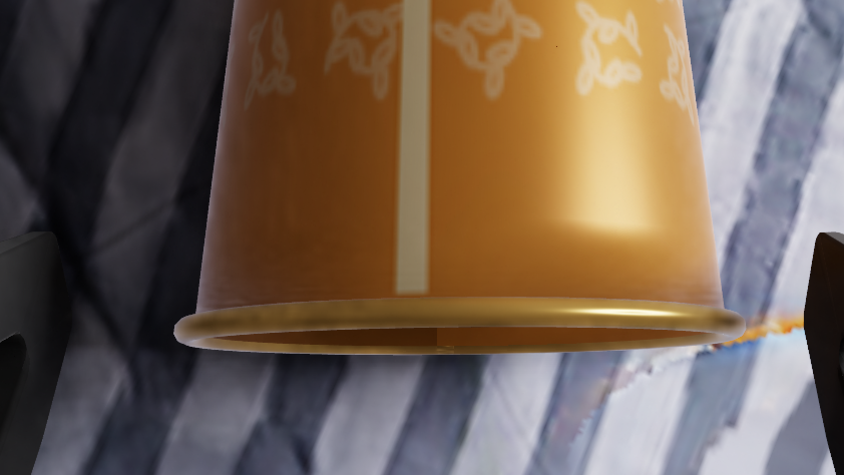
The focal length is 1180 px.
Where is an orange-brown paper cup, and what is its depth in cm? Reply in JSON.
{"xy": [451, 141], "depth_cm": 12.3}
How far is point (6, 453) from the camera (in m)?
0.13
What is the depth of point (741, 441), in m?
0.19
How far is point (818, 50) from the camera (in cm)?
20.0
